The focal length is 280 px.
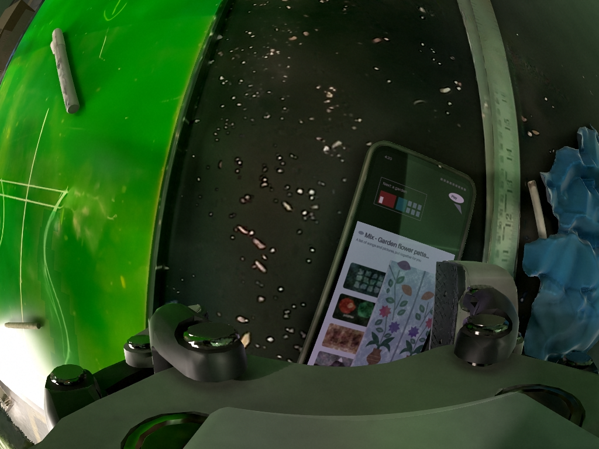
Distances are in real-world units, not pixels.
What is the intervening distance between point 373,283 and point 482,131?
139 millimetres

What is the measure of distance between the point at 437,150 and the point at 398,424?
180 millimetres

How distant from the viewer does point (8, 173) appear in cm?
15.8

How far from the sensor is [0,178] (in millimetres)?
158

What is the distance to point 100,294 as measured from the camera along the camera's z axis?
154mm

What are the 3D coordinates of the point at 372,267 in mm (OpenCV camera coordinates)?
(41, 24, 153)

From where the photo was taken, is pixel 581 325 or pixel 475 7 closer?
pixel 581 325

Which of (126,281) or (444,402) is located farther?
(126,281)

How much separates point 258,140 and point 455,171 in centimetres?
12.7

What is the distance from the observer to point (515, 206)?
6.29 inches

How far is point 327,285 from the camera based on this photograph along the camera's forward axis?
0.500ft

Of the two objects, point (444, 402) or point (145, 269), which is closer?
point (444, 402)

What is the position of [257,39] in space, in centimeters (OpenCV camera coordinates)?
(-3.0, -13.5, 16.9)

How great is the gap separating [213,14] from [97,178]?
0.148m

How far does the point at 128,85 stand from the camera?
0.524 feet

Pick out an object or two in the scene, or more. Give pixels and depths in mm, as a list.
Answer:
- white chalk stick [533, 194]: 160 mm
- long ruler [485, 124]: 165 mm
- marker [65, 71]: 150 mm

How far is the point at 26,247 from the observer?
15.6 centimetres

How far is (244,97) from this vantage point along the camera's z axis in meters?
0.168
